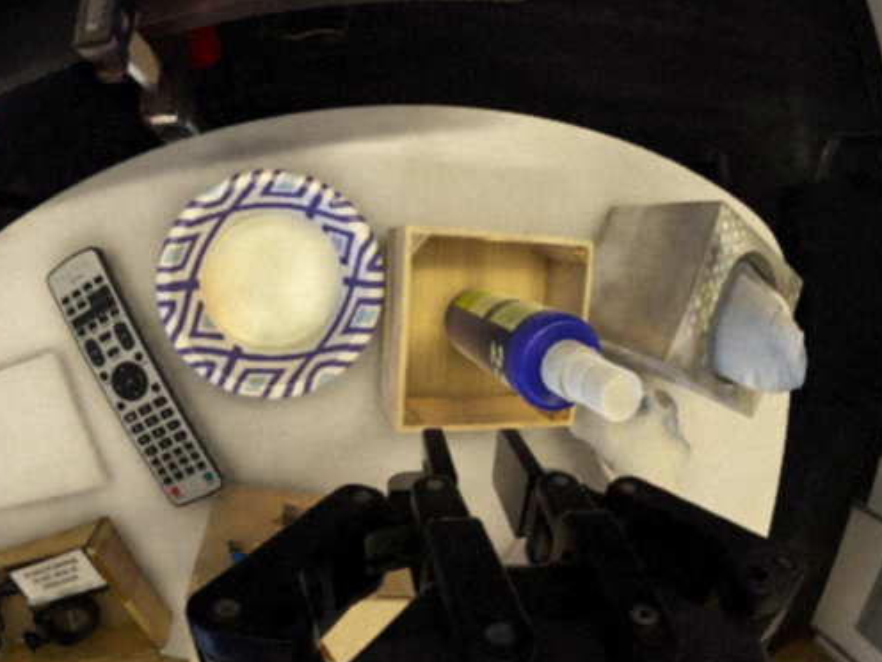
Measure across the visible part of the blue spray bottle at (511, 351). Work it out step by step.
Actual span: about 4.6 cm
Opposite edges: (498, 378), (537, 304)
Span in the image = sqrt((537 - 498)^2 + (378 - 304)^2) = 84 px
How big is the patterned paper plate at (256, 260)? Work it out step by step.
Actual span: about 15.0 cm
Opposite edges: (270, 169), (270, 398)
Span in the image = 398 - 169 = 229 px
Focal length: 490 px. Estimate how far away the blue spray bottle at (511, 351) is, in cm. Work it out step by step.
Distance = focal length * actual span / span in the image = 490 * 4.6 / 84 = 26.8 cm
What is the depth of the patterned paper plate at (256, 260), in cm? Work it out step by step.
Distance = focal length * actual span / span in the image = 490 * 15.0 / 229 = 32.1 cm
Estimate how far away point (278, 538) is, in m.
0.10
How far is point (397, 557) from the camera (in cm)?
11.6
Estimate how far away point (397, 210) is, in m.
0.34
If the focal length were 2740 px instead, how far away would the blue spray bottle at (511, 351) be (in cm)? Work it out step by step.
Distance = focal length * actual span / span in the image = 2740 * 4.6 / 84 = 150.0 cm
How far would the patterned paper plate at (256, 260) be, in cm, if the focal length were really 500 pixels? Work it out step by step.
Distance = focal length * actual span / span in the image = 500 * 15.0 / 229 = 32.8 cm
